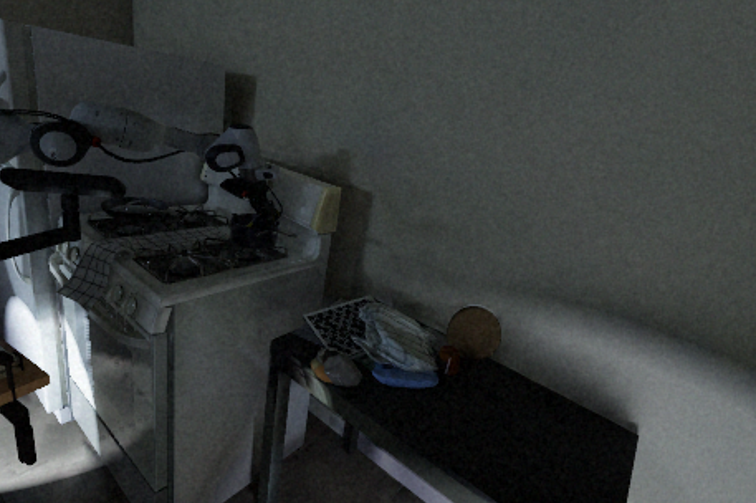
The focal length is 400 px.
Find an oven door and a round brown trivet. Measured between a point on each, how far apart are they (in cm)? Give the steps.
Oven door: at (126, 399), depth ≈ 127.5 cm
Round brown trivet: at (477, 340), depth ≈ 133.9 cm
Difference across the image ≈ 115.0 cm
Depth difference = 133.9 - 127.5 = 6.4 cm
Total distance = sqrt(difference across the image^2 + depth difference^2) = sqrt(115.0^2 + 6.4^2) = 115.2 cm
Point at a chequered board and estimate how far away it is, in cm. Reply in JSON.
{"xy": [344, 325], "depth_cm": 132.9}
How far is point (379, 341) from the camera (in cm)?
128.2
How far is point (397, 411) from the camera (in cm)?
105.5
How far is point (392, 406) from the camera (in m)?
1.07
